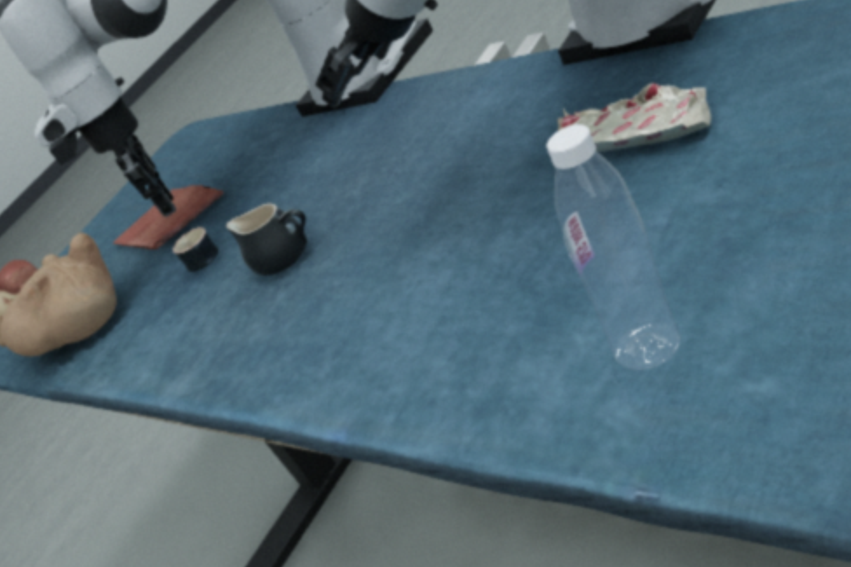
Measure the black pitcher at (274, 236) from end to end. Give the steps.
Real size ≈ 9.9 cm
Opposite edges: (240, 254), (305, 222)
Size in the image = sqrt((305 - 240)^2 + (254 - 222)^2) = 72 px
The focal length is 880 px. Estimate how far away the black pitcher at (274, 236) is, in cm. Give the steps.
Depth = focal length * real size / size in the image = 880 * 9.9 / 72 = 121.0 cm
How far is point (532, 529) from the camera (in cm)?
160.7
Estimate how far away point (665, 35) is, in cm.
106.8
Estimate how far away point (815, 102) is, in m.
0.86
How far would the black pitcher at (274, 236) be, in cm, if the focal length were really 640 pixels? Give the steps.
Depth = focal length * real size / size in the image = 640 * 9.9 / 72 = 88.0 cm
